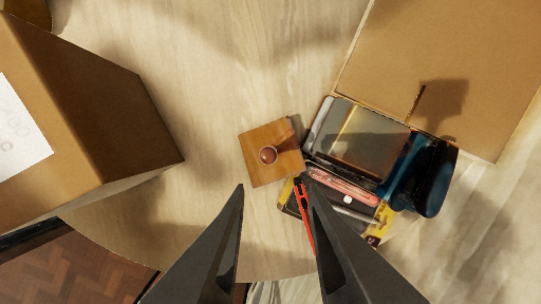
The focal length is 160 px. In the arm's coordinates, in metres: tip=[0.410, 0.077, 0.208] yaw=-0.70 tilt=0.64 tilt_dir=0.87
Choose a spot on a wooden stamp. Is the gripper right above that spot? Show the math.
Wooden stamp: at (275, 164)
Going straight down, the gripper lands at: (273, 163)
Gap right in the picture ≈ 0.002 m
Gap up in the picture ≈ -0.001 m
Picture right, in the arm's axes = (cos(yaw), sin(yaw)) = (cos(-0.70), sin(-0.70)) = (0.765, -0.644)
Picture up, in the arm's axes = (-sin(yaw), cos(yaw)) = (0.644, 0.765)
Move = gap right · picture right + gap up · picture up = 0.002 · (0.765, -0.644) + (-0.001) · (0.644, 0.765) = (0.001, -0.002) m
Target = tip + move = (0.410, 0.077) + (0.001, -0.002) = (0.411, 0.075) m
Length of the move = √(0.001² + (-0.002)²) = 0.002 m
Lined up (within 0.02 m)? 0.002 < 0.02, so yes
